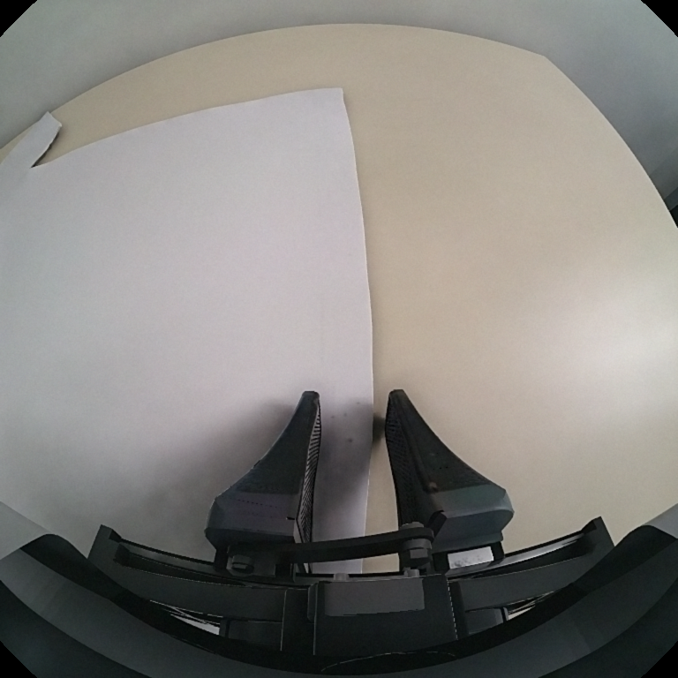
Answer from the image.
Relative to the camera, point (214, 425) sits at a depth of 139 mm.
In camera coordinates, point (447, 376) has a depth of 148 mm.
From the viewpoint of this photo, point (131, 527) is 122 mm away.
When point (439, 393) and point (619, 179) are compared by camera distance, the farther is point (619, 179).
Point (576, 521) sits 125 mm from the camera.
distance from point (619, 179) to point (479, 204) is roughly 214 mm
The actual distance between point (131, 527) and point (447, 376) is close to 188 mm.
